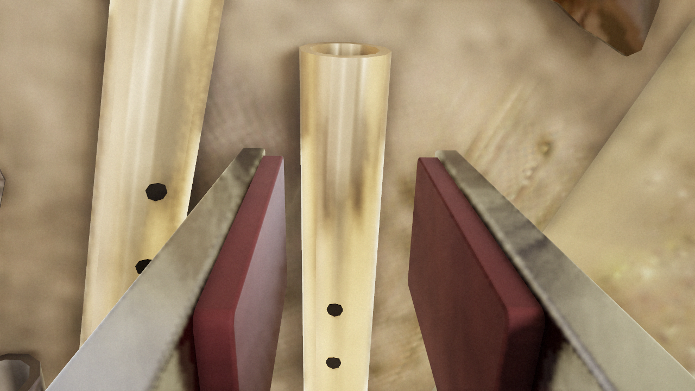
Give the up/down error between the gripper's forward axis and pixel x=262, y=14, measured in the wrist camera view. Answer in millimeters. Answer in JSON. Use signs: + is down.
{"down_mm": -32}

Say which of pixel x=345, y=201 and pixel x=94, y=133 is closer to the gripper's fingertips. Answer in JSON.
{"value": "pixel x=345, y=201"}

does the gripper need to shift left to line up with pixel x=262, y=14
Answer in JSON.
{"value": true}

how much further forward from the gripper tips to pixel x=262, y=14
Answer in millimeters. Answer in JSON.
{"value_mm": 14}

